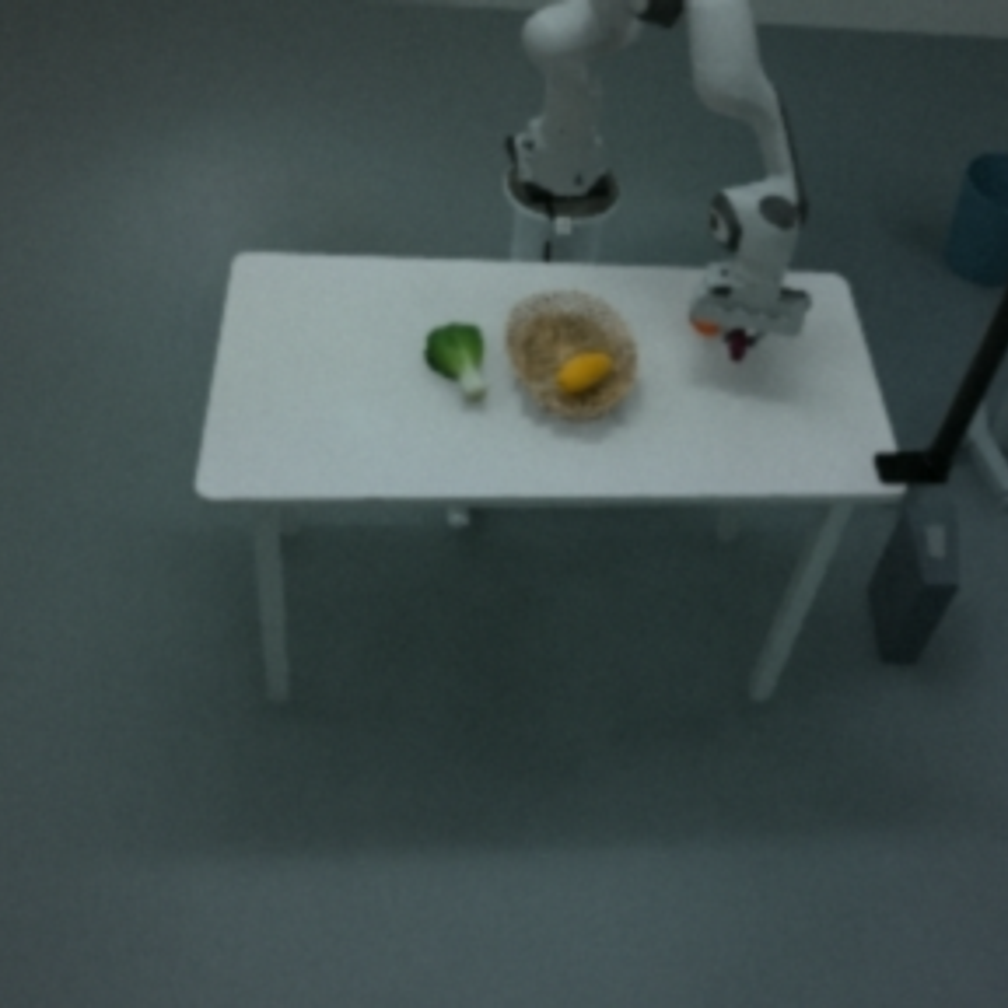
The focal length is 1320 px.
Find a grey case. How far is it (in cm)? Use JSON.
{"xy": [911, 593], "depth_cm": 279.4}
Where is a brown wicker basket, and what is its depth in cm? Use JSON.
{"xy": [547, 334], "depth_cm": 242.6}
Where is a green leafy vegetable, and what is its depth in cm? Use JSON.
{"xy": [463, 344], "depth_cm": 231.6}
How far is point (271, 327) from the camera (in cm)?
237.7
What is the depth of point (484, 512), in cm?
312.8
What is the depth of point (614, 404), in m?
2.254
